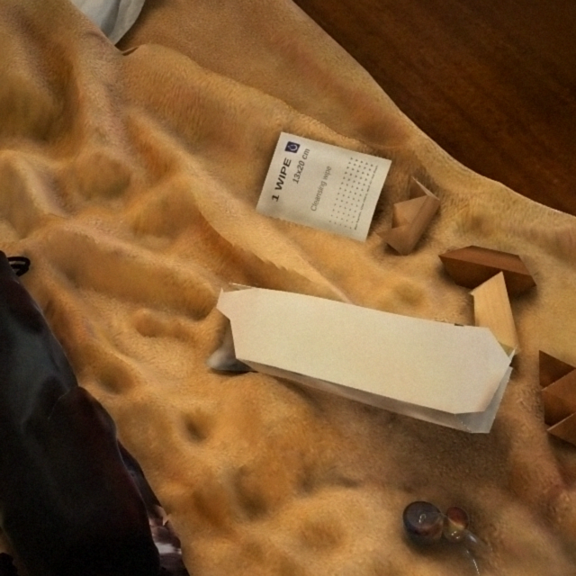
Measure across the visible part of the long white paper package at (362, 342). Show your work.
Physical size ~ 5.7 cm
Endpoints: (349, 398), (371, 309)
Size in pixels = sqrt((371 - 349)**2 + (398 - 309)**2) = 92 px
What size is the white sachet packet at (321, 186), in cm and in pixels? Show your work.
Physical size ~ 7.8 cm
Endpoints: (268, 172), (377, 201)
Size in pixels = sqrt((377 - 268)**2 + (201 - 172)**2) = 113 px
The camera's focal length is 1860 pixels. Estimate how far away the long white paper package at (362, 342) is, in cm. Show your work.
Depth = focal length * physical size / size in pixels = 1860 * 5.7 / 92 = 115.2 cm
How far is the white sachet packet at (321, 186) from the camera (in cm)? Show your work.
Depth = focal length * physical size / size in pixels = 1860 * 7.8 / 113 = 128.4 cm
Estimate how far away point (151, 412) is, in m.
1.145
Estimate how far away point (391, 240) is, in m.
1.232
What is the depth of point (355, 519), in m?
1.103
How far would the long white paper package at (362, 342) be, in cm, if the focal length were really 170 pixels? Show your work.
Depth = focal length * physical size / size in pixels = 170 * 5.7 / 92 = 10.5 cm
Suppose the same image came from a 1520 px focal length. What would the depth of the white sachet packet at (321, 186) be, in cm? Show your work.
Depth = focal length * physical size / size in pixels = 1520 * 7.8 / 113 = 104.9 cm
